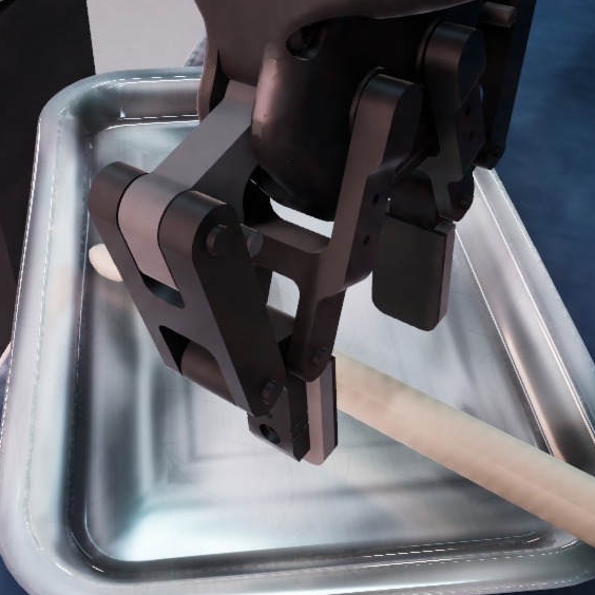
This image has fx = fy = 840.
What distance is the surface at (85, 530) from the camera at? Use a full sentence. The surface at (85, 530) appears at a camera distance of 24.5 centimetres.
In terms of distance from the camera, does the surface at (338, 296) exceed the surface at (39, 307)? No.
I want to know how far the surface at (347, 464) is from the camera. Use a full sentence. The surface at (347, 464) appears at a camera distance of 26.7 centimetres.
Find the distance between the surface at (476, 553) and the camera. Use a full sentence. Measured from the camera, the surface at (476, 553) is 23.7 centimetres away.
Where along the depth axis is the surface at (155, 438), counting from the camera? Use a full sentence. The image puts the surface at (155, 438) at a depth of 26.8 centimetres.
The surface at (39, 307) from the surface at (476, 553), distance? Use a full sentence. A string stretched from the surface at (39, 307) to the surface at (476, 553) would measure 15.8 centimetres.
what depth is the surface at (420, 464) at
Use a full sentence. The surface at (420, 464) lies at roughly 26.8 centimetres from the camera.
